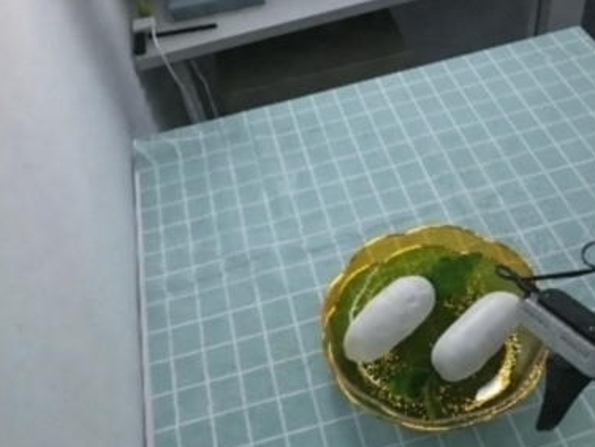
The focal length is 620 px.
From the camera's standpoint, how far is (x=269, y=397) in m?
0.699

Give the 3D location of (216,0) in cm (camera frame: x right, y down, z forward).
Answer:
(-16.7, -46.0, 140.4)

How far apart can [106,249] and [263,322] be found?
21.3 centimetres

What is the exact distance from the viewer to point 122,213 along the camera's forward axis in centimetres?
92.0

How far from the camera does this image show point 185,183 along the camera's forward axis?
0.996 m

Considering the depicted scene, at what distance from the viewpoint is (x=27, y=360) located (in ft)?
1.627

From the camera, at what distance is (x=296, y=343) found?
0.747 metres

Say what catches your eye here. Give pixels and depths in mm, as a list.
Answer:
- white radish [415, 292]: 682 mm

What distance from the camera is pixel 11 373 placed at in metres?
0.466

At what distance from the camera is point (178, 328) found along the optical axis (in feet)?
2.605

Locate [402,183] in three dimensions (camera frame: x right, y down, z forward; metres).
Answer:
(0.155, -0.055, 0.911)

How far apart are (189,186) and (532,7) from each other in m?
1.467

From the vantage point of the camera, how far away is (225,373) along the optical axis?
0.734 meters

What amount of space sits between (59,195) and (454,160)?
21.26 inches

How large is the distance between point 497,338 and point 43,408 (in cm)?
43.8
